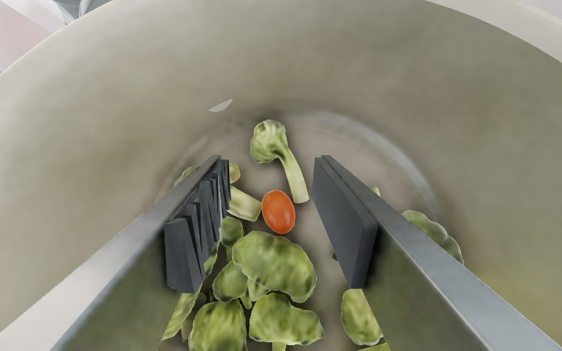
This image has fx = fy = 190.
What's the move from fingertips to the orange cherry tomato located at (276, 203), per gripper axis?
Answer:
2 mm right, then 34 mm down, then 35 mm forward
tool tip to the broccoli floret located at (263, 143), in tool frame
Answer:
6 mm left, then 3 mm up, then 54 mm forward
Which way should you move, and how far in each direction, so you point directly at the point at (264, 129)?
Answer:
5 mm left, then 11 mm up
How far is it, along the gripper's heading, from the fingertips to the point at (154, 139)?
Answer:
47 mm
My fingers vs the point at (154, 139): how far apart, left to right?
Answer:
73 mm left
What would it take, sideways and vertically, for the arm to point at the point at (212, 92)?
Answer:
35 mm left, then 35 mm up
